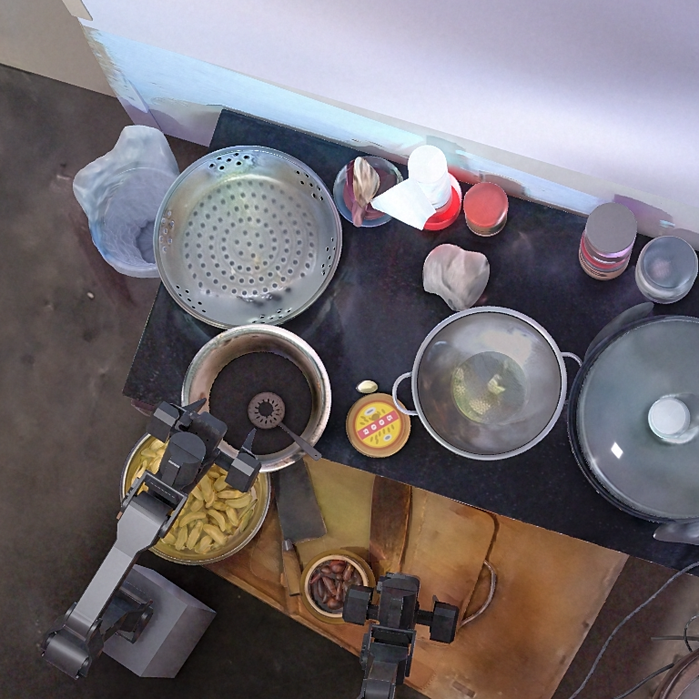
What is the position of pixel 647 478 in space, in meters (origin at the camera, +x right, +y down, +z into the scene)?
(0.475, 0.205, 4.364)

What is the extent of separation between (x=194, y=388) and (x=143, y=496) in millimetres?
431

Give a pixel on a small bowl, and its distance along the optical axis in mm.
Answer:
(348, 214), 4534 mm

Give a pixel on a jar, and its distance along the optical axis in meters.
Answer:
(617, 239), 4.265 meters

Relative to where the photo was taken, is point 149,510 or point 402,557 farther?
point 402,557

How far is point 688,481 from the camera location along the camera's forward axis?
435.6cm

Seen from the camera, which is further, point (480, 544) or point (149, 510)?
point (480, 544)

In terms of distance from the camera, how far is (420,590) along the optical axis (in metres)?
4.696

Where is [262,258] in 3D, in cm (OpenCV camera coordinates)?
(-14.5, -15.2, 456.0)

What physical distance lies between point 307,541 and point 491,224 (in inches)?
26.62

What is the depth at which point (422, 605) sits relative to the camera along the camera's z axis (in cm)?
469.3

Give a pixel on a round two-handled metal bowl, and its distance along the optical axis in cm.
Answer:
[547,391], 447.0 cm

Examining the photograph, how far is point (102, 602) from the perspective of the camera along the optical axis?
13.317 ft

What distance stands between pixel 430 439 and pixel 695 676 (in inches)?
22.79

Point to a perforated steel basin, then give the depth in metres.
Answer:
[261,238], 4.564 metres

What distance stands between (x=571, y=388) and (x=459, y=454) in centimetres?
23.6

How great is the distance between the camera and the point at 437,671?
15.399 feet

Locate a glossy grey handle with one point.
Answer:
(672,531)

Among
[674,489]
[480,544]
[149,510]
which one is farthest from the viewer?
[480,544]

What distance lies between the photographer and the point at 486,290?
4.533 metres

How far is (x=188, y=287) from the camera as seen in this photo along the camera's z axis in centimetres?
454.6

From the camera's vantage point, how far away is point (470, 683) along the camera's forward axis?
468.8cm
